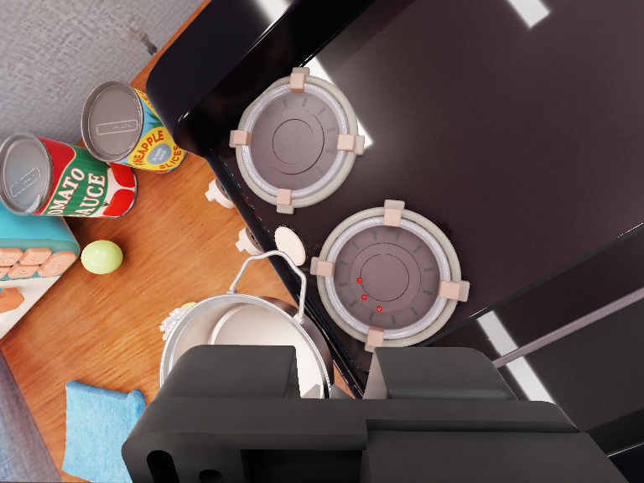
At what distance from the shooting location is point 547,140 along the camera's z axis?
159 millimetres

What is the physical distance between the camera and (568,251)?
157 mm

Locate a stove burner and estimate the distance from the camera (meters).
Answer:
(293, 158), 0.197 meters

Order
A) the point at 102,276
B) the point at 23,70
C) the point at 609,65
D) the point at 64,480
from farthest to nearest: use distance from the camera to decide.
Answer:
the point at 64,480 > the point at 102,276 > the point at 23,70 > the point at 609,65

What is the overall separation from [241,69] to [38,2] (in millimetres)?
181

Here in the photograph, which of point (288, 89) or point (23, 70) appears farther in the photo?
point (23, 70)

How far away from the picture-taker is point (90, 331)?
13.13 inches

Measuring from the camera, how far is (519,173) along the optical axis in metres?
0.163

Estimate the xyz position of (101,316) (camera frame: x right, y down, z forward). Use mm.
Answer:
(-247, 84, 328)

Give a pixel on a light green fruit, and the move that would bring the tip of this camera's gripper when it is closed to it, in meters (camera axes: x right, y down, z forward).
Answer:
(110, 253), offset (-0.212, -0.065, 0.140)

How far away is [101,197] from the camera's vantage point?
274 millimetres

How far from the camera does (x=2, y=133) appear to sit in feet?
0.906

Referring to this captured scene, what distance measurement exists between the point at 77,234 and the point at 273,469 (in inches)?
15.78

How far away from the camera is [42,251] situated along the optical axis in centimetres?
27.4

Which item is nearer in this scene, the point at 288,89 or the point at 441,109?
the point at 441,109

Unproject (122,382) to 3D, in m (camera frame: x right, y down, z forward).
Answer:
(-0.221, 0.156, 0.323)

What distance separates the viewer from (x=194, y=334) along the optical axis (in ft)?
0.575

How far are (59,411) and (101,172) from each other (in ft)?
0.993

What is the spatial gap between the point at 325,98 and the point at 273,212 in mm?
82
